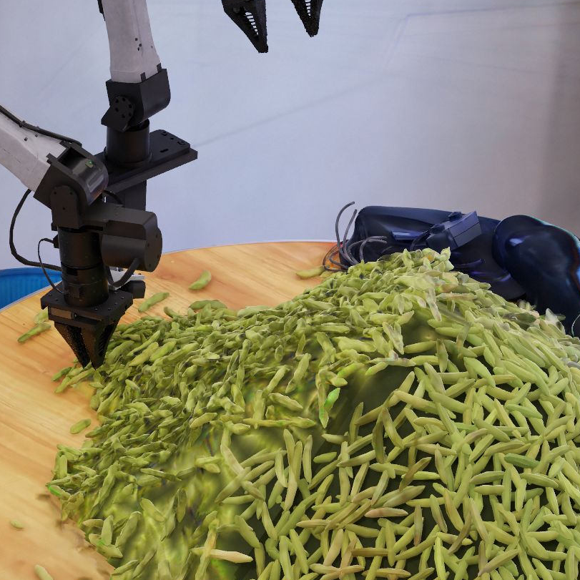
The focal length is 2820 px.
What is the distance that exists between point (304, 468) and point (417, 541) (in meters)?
0.163

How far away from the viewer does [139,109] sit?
402.3 cm

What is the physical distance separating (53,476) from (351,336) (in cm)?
41.2

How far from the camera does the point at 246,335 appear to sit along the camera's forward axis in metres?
3.418

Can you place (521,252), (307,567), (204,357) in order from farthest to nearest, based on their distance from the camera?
(521,252) → (204,357) → (307,567)

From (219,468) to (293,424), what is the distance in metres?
0.101

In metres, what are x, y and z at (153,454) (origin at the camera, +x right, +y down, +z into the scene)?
(-0.163, 0.196, 3.361)

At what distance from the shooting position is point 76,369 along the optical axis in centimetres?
364.2

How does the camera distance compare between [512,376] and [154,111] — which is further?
[154,111]

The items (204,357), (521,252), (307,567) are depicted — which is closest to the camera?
(307,567)

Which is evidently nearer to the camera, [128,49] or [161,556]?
[161,556]

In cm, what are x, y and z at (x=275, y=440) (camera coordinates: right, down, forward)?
(-1.7, 17.6, 329.0)

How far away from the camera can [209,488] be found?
3292 mm

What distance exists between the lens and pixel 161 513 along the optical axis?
10.905ft

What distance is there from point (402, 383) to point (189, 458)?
0.271 m

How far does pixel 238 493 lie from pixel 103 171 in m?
0.468

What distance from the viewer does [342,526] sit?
3.227m

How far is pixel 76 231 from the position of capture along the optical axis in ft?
11.433

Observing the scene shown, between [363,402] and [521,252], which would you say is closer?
[363,402]

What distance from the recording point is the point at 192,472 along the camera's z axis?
10.892 feet

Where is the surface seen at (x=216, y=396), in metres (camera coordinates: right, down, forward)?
(-0.088, 0.127, 3.363)

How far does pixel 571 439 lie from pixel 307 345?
333 mm

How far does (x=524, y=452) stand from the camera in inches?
128.19
